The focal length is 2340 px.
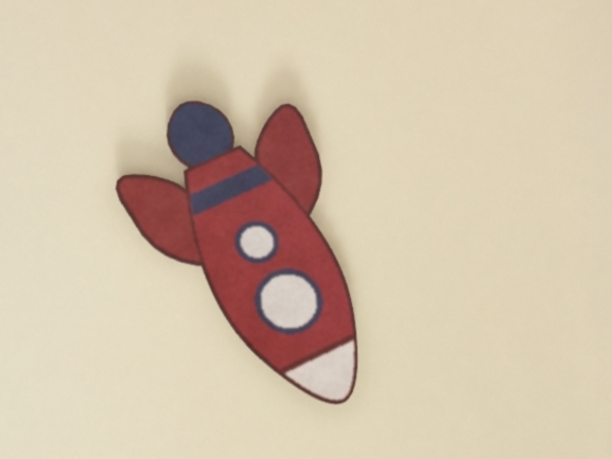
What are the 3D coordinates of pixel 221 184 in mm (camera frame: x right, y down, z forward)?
(-19, -10, 514)

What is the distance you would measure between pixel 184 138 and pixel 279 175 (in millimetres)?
23

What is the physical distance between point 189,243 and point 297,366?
0.117 feet

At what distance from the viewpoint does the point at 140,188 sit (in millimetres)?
511

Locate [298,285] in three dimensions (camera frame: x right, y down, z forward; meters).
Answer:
(-0.002, 0.012, 0.510)

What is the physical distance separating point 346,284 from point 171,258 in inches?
1.52

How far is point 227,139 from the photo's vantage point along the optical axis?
517mm

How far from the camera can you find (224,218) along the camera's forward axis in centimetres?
51.2

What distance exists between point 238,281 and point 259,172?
0.084 feet

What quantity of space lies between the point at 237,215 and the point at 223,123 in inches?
0.85

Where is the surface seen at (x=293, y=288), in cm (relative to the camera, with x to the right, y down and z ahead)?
(-0.3, 1.3, 50.9)

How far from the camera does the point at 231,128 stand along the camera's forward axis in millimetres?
518

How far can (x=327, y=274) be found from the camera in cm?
51.1

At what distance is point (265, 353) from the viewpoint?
1.652ft

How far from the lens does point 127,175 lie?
511mm

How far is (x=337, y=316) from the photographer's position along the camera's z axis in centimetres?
50.9

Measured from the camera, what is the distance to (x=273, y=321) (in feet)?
1.661
